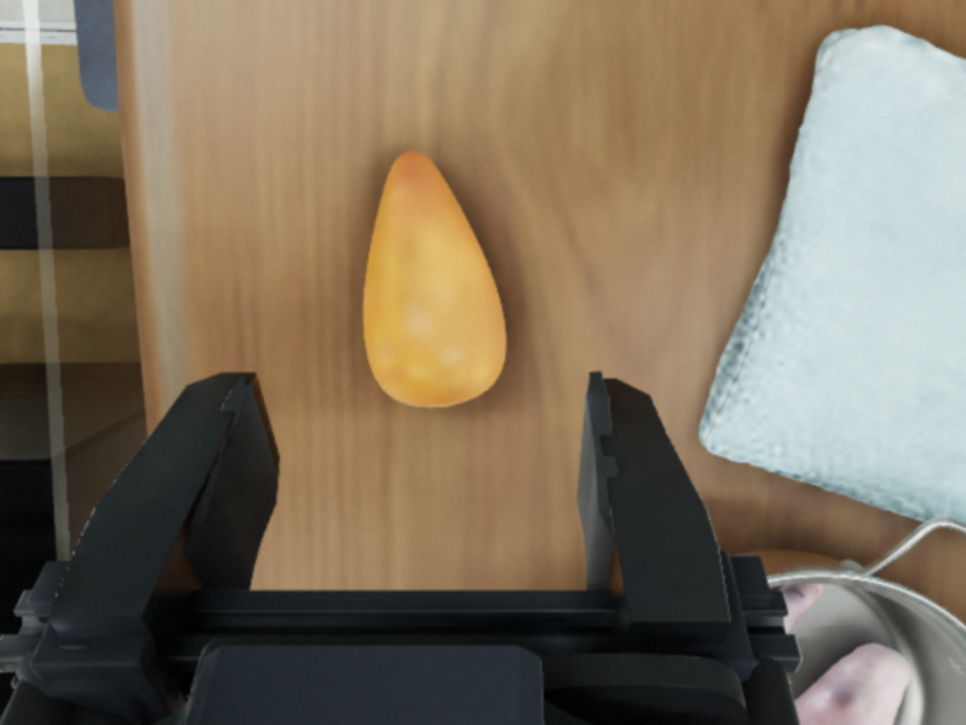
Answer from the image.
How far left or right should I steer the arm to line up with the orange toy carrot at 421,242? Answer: 5 mm to the left.
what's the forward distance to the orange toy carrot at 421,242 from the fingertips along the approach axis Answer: 51 mm.
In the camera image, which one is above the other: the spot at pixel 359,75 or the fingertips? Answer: The spot at pixel 359,75.
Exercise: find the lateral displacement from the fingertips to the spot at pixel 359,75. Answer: 22 mm to the left.
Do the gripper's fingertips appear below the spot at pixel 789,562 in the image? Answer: No.
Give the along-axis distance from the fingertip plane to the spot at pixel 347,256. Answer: 70 mm.
